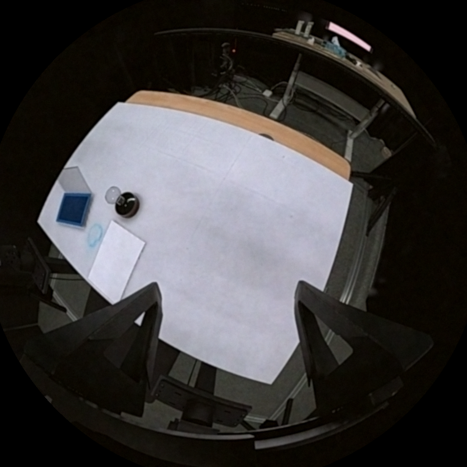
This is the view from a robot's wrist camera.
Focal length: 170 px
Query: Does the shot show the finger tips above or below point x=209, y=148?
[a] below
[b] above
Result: a
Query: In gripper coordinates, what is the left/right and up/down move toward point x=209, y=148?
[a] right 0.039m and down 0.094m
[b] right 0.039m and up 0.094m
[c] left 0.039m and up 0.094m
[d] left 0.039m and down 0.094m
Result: c
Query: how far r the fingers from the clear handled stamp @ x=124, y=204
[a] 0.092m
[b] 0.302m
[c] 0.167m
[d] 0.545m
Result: b
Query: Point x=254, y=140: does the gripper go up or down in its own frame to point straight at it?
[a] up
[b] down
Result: a
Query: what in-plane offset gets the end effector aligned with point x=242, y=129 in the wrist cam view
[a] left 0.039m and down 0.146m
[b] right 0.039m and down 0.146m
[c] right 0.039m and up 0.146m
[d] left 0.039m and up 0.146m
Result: c
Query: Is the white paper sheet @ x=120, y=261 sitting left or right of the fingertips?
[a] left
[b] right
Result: a
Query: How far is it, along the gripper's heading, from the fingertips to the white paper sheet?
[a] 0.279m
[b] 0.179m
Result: b
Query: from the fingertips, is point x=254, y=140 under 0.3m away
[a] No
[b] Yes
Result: a
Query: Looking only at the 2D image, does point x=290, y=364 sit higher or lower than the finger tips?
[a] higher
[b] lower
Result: b
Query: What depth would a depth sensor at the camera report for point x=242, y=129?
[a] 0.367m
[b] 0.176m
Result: a
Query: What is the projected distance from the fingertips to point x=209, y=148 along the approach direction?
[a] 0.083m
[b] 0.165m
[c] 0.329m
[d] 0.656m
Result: c
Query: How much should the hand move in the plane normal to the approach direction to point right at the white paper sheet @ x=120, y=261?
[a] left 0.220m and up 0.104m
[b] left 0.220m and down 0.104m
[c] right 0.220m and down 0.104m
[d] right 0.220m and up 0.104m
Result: b
